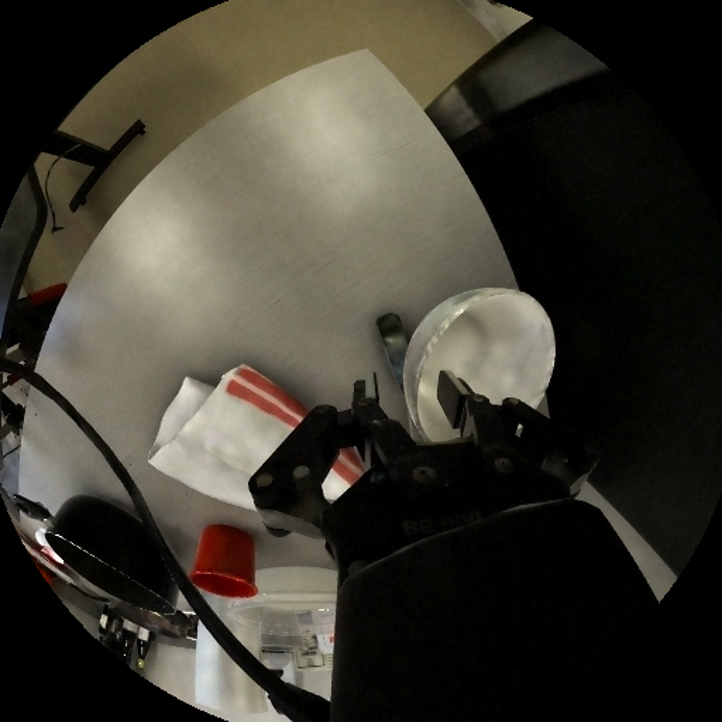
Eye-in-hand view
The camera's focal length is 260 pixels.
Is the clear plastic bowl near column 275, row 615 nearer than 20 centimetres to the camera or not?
no

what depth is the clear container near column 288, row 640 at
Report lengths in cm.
32.2 centimetres

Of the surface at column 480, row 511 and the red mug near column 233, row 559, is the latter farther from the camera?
yes

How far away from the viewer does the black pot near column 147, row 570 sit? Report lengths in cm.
18.7 centimetres

